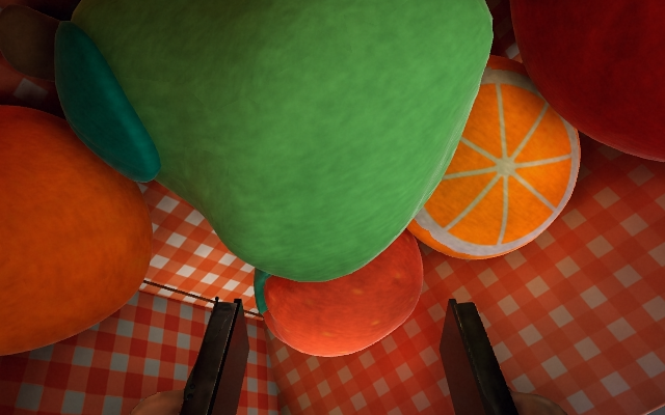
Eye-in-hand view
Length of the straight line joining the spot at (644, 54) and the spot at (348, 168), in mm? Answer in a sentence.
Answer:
The spot at (644, 54) and the spot at (348, 168) sit about 55 mm from each other.
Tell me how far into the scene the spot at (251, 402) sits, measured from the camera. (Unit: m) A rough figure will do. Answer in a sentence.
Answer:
From the viewpoint of this photo, the spot at (251, 402) is 0.16 m away.
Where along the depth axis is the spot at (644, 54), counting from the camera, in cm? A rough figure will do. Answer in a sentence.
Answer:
The camera sees the spot at (644, 54) at a depth of 7 cm.
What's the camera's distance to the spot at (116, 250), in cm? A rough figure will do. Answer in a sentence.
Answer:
The spot at (116, 250) is at a depth of 9 cm.
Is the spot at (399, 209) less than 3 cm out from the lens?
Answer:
nope
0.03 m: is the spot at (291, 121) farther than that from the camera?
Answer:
yep
